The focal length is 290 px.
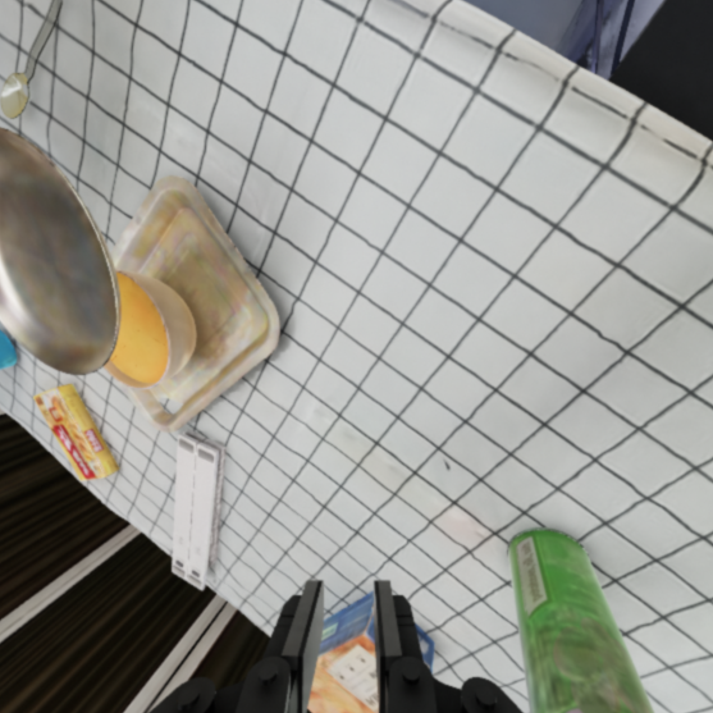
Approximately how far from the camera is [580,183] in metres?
0.187

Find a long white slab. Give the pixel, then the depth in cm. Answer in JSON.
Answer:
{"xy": [196, 471], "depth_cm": 37.5}

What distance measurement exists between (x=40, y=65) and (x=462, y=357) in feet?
1.648

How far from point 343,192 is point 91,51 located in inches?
11.13

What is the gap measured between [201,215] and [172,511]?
1.409 ft

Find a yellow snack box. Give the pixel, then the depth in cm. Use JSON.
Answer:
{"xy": [72, 439], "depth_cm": 45.1}

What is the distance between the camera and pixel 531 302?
8.38 inches

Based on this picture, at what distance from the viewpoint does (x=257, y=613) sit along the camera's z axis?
44.1cm

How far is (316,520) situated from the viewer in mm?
343

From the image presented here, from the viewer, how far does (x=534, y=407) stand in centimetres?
23.1

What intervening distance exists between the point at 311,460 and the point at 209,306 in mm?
200

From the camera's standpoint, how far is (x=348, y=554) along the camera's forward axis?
34.3 cm

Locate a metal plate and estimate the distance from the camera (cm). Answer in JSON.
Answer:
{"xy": [56, 251], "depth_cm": 19.3}

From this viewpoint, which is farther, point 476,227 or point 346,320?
point 346,320

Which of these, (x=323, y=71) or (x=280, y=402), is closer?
(x=323, y=71)

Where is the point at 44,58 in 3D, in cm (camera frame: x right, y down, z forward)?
(-30.6, -29.2, 31.4)

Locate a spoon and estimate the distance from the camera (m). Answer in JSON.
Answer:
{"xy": [12, 103], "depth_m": 0.333}

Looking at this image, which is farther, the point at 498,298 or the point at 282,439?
the point at 282,439

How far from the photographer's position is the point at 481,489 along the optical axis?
0.867 ft

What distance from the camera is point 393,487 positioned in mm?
299

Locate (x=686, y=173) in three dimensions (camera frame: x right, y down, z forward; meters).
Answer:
(0.195, -0.107, 0.171)
